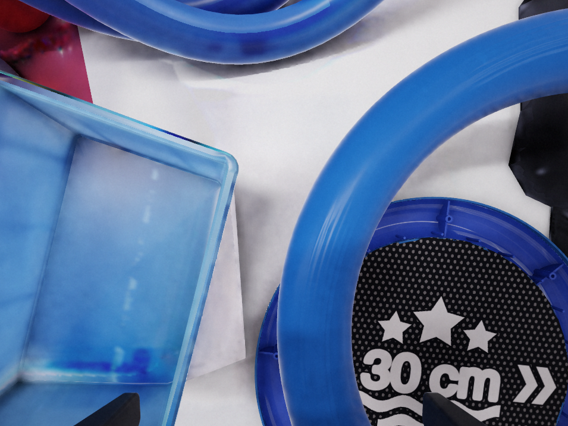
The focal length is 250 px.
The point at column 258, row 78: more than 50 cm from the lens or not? No
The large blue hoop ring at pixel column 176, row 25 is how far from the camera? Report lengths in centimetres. The distance between the lens and the large blue hoop ring at pixel column 176, row 25 is 17.9 cm.
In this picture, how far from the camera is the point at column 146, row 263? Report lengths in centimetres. The point at column 146, row 263 is at a depth of 19.5 cm.
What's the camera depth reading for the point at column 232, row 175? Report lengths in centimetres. Measured from the camera, the point at column 232, row 175 is 13.7 cm away.
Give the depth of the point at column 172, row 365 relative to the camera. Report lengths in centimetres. From the viewpoint of this photo, the point at column 172, row 365 is 20.1 cm away.
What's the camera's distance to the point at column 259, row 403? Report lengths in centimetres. Along the camera's viewing axis, the point at column 259, row 403 is 22.1 cm out.
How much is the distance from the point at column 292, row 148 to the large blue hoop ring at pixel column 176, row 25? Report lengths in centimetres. The point at column 292, row 148 and the large blue hoop ring at pixel column 176, row 25 sit about 12.3 cm from each other.
